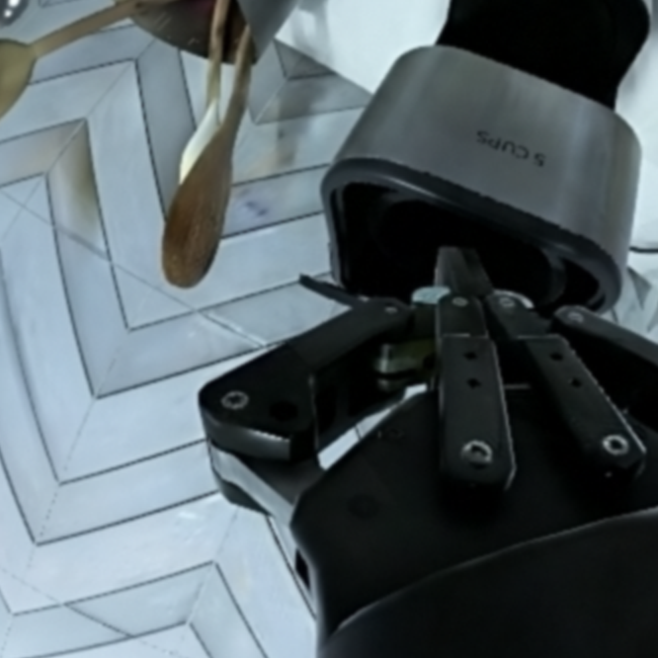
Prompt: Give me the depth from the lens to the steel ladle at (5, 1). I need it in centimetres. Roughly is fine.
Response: I'd say 22 centimetres.

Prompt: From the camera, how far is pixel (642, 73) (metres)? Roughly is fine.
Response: 0.30 metres from the camera.

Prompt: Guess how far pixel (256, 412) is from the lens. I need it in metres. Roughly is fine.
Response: Maybe 0.09 metres.

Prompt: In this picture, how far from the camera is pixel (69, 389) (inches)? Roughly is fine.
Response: That's 15 inches.

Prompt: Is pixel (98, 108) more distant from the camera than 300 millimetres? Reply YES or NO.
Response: YES

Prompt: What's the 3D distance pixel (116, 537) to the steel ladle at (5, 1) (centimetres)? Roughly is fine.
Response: Around 41 centimetres, point to point.

